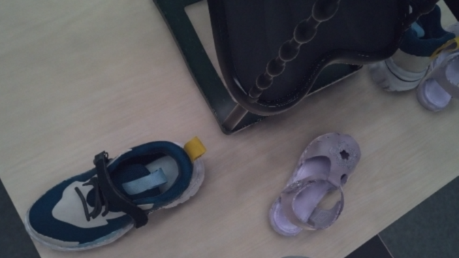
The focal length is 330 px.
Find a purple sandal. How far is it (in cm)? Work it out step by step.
Pixel: (338, 158)
Endpoints: (290, 236), (349, 135)
Size in pixels = sqrt((349 - 290)^2 + (236 - 135)^2) = 117 px
True size: about 16.7 cm
Distance from the camera = focal length * true size / size in pixels = 330 * 16.7 / 117 = 47.1 cm
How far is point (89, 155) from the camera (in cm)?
44.4
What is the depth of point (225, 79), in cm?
37.8
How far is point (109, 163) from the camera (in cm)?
36.2
